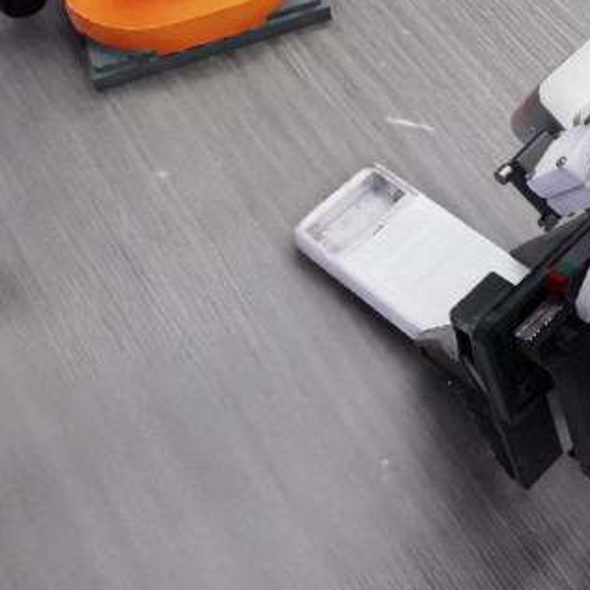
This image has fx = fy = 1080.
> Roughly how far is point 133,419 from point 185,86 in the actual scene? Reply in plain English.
I'd say 0.184 metres.
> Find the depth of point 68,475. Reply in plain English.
Roughly 0.458 metres from the viewpoint.
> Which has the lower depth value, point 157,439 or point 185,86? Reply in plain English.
I'd say point 157,439.
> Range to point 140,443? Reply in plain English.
0.460 metres, roughly.
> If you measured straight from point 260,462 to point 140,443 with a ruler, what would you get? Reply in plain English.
It's about 0.052 metres.
